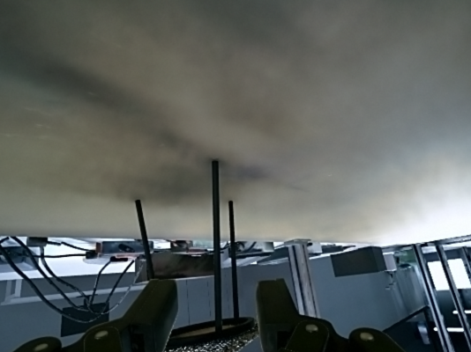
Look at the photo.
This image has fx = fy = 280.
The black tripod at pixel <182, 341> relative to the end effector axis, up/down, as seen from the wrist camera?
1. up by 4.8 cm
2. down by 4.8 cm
2. down by 4.8 cm
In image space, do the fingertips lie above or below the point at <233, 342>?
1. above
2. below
1. above
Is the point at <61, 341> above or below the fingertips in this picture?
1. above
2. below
2. below
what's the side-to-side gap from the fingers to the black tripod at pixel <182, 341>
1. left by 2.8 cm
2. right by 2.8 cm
1. left by 2.8 cm
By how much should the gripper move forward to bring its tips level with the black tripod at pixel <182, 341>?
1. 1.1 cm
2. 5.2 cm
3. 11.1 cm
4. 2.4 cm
4. 2.4 cm
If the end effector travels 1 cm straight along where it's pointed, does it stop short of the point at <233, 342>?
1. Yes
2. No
1. Yes
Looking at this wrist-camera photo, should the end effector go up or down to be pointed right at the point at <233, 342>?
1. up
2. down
2. down
